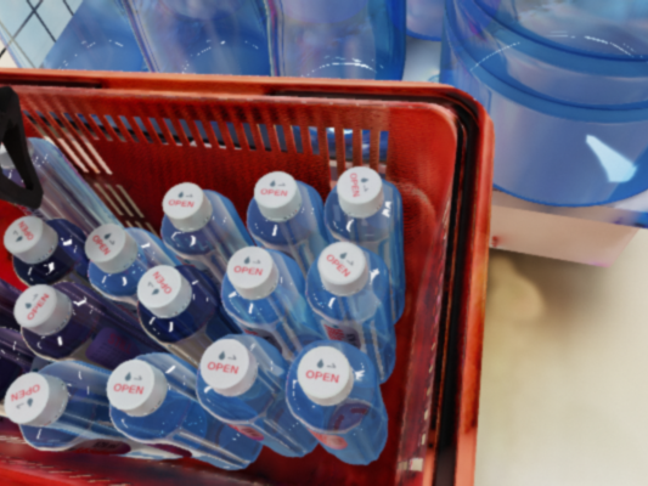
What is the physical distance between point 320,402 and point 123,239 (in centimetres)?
18.0

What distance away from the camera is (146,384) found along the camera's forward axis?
12.84 inches

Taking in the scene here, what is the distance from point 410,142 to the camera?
409 millimetres

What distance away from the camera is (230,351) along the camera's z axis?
0.329 metres

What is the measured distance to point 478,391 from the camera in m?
0.283

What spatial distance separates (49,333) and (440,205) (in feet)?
0.998

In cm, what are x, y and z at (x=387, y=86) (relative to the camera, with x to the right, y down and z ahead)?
(4.6, -11.3, 38.9)

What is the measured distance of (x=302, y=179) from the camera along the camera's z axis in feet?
1.553

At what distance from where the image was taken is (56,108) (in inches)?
18.14

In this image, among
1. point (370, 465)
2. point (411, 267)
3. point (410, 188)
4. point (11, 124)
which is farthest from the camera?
point (411, 267)

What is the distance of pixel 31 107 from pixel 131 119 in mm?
96

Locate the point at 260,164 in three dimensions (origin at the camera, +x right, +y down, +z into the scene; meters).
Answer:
(-0.055, -0.068, 0.468)

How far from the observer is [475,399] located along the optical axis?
28.1cm

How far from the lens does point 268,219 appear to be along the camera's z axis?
0.392 meters

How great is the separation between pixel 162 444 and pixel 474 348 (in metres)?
0.211

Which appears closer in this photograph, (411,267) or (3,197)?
(3,197)

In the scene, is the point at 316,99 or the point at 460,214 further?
the point at 316,99

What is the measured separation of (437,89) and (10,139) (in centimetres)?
28.3

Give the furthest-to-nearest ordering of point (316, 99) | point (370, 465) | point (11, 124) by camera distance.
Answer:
point (370, 465), point (316, 99), point (11, 124)

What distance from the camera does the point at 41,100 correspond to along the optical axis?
455 millimetres

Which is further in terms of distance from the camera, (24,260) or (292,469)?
(292,469)

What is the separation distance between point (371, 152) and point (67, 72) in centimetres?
26.3

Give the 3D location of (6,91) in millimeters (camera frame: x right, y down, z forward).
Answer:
(-188, -90, 317)
